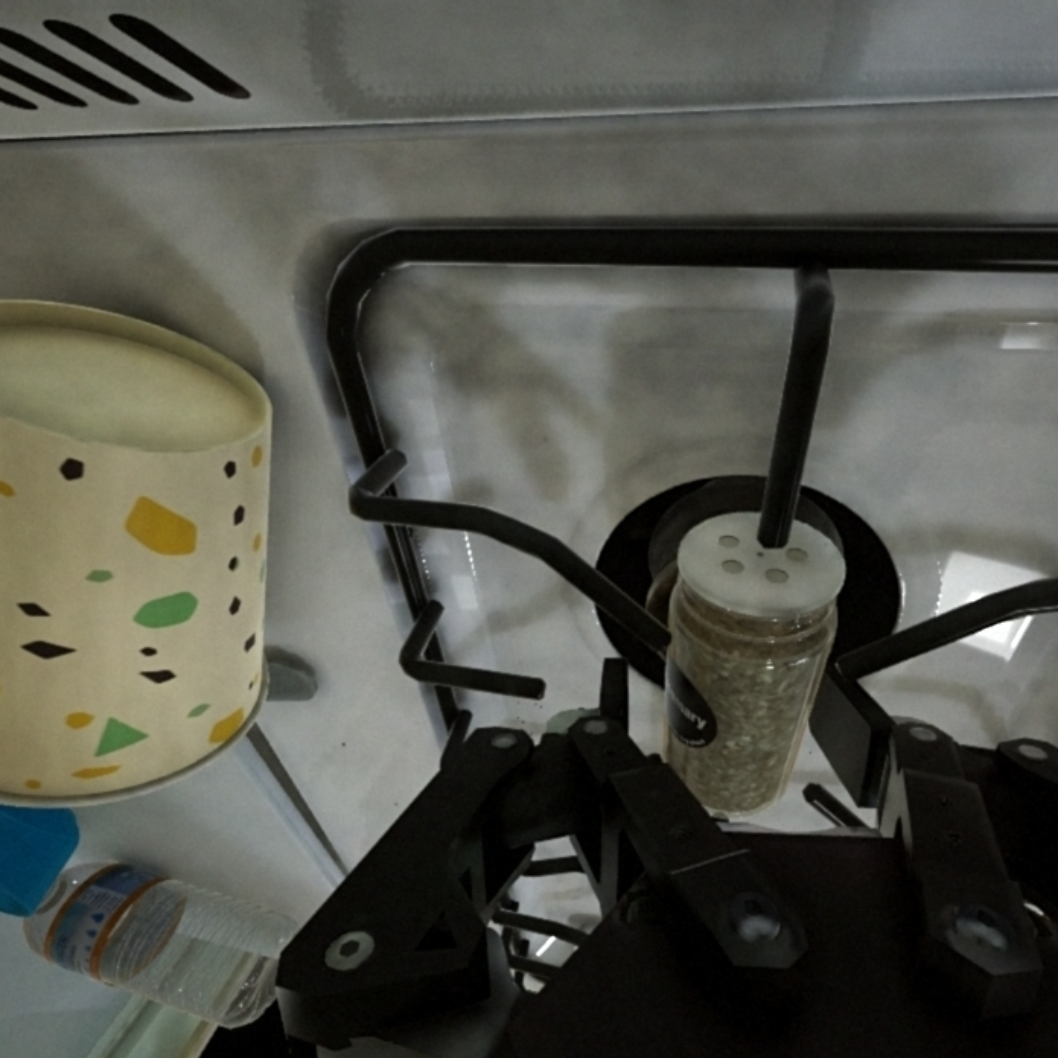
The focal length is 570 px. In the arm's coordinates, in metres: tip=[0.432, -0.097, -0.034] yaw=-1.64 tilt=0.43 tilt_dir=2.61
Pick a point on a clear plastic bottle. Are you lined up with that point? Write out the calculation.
Clear plastic bottle: at (122, 932)
Where the gripper would land: (720, 642)
Error right in the picture ≈ -0.345 m
Error up in the picture ≈ -0.281 m
Picture right, in the arm's axes = (cos(yaw), sin(yaw)) = (cos(-1.64), sin(-1.64)) = (-0.069, -0.998)
Picture up, in the arm's axes = (-sin(yaw), cos(yaw)) = (0.998, -0.069)
Move = error right × picture right + error up × picture up = -0.345 × (-0.069, -0.998) + (-0.281) × (0.998, -0.069) = (-0.257, 0.364) m
Goal = tip + move = (0.432, -0.097) + (-0.257, 0.364) = (0.175, 0.267) m
Distance to move = √((-0.257)² + 0.364²) = 0.446 m
Lined up (within 0.02 m)? 0.446 ≥ 0.02, so no
